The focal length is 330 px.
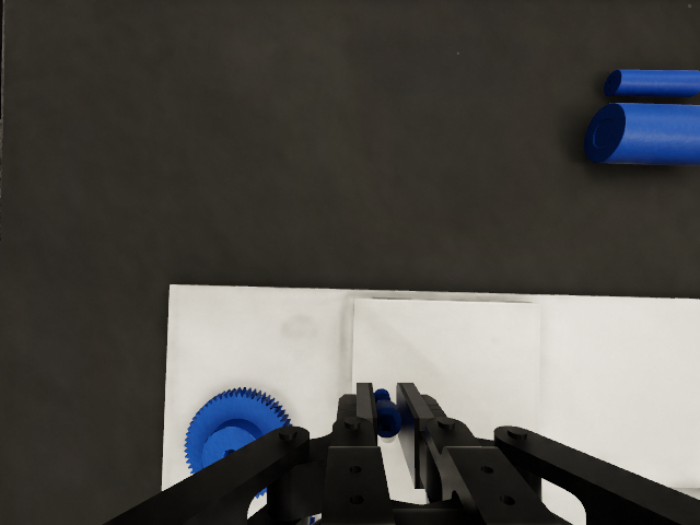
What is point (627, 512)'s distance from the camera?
0.07 m

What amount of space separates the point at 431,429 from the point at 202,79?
23.2 cm

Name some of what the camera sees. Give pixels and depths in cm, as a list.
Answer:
- thin blue cylinder (641, 80): 19.2 cm
- thick blue cylinder (654, 142): 17.6 cm

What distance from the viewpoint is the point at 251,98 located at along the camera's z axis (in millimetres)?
210

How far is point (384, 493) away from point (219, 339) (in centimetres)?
16.4

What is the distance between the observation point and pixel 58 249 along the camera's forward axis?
210 millimetres

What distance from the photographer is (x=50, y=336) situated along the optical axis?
209 mm

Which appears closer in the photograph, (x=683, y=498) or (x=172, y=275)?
(x=683, y=498)

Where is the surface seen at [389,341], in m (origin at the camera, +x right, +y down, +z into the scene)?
(0.022, 0.044, 0.185)

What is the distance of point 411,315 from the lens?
185mm

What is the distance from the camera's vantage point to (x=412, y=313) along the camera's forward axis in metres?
0.18

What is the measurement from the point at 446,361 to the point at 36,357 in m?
0.25

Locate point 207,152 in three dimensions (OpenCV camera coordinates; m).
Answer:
(-0.090, -0.069, 0.210)

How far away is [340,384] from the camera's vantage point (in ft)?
0.65

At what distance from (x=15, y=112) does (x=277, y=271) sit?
0.20m

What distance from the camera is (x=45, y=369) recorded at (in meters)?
0.21
